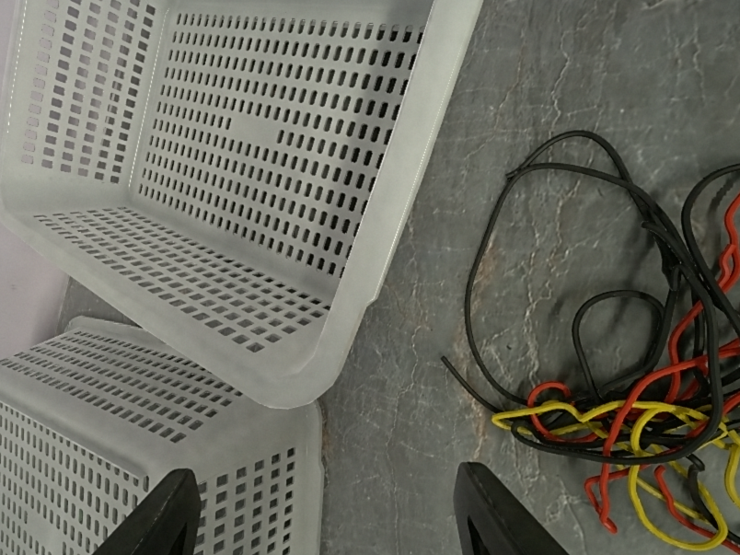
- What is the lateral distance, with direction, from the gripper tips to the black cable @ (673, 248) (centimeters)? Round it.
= right by 15
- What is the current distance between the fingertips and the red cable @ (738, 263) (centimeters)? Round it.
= 20
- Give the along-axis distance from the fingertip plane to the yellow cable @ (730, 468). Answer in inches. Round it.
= 2
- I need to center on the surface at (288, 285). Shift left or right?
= left
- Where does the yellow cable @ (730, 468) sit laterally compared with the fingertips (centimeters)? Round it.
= right by 17
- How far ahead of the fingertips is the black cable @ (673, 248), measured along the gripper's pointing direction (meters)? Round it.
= 0.09
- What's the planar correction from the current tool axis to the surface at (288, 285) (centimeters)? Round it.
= left by 2, down by 4
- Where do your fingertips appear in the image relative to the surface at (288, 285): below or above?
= below
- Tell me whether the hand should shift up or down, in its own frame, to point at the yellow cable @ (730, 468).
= down
